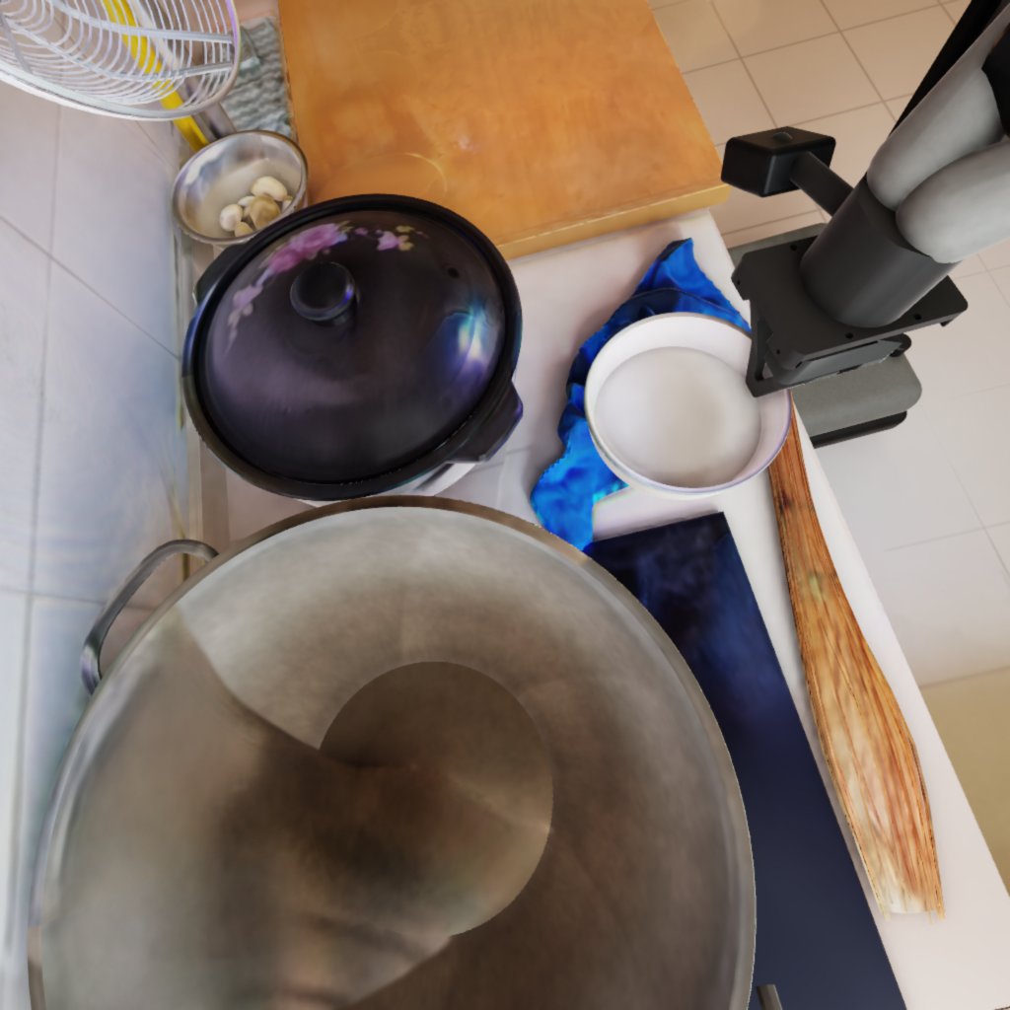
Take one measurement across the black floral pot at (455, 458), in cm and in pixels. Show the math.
Actual span ≈ 27.8 cm
Edges: (181, 365), (521, 332)
Apparent span = √((521 − 181)² + (365 − 332)²) = 342 px
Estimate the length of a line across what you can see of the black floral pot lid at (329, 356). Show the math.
Actual span ≈ 25.0 cm
Edges: (213, 419), (490, 270)
Apparent span = √((490 − 213)² + (419 − 270)²) = 315 px
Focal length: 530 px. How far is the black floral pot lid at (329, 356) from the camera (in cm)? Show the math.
Distance from the camera = focal length × actual span ÷ apparent span = 530 × 25.0 ÷ 315 = 42.1 cm
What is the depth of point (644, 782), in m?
0.305
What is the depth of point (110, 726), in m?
0.296
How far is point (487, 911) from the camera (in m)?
0.342
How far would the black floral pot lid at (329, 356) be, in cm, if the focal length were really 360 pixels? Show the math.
Distance from the camera = focal length × actual span ÷ apparent span = 360 × 25.0 ÷ 315 = 28.6 cm
